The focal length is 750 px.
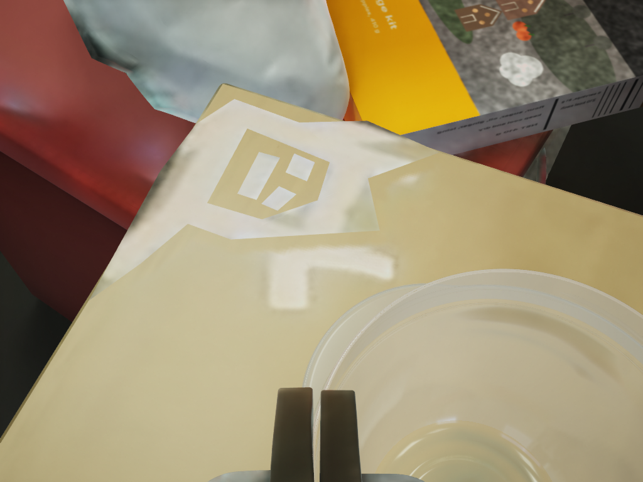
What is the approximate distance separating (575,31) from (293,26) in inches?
8.98

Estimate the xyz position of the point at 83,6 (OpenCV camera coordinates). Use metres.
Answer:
(-0.134, -0.132, 0.425)

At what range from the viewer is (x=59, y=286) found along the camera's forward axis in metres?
0.933

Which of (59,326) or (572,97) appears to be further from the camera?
(59,326)

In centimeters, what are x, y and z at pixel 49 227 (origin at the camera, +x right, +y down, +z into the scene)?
(-26.6, -1.3, 73.9)

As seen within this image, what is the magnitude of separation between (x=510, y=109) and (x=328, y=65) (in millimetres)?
135

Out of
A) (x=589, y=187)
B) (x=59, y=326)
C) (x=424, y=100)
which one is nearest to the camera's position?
(x=424, y=100)

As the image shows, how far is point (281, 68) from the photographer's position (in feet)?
1.588

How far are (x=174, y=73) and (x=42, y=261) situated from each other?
494mm

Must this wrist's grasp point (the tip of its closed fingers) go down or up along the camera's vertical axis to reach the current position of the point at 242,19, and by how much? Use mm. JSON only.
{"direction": "up", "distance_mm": 175}

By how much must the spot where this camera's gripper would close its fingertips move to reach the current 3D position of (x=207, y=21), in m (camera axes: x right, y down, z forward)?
(-0.068, -0.172, 0.302)

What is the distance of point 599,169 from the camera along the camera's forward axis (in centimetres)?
124.4

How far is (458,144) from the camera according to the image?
1.799ft

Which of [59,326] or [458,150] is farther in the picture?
[59,326]

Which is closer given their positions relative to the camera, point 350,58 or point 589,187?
point 350,58

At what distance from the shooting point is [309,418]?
0.453 ft

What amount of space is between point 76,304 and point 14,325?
0.196m

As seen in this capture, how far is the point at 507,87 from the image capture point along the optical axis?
539 millimetres

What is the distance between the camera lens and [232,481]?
0.404 ft

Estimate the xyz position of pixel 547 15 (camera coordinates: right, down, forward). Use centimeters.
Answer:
(17.3, -17.2, 57.6)

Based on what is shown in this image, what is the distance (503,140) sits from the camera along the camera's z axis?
56.3 centimetres

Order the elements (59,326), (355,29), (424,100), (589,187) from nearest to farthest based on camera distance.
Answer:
(424,100) → (355,29) → (59,326) → (589,187)

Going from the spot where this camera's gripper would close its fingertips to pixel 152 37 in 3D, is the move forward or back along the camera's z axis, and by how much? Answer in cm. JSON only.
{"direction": "forward", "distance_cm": 29.5}

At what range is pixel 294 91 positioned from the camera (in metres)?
0.493

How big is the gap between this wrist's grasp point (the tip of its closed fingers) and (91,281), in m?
0.699

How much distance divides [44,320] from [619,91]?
33.82 inches

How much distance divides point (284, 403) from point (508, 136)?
1.492ft
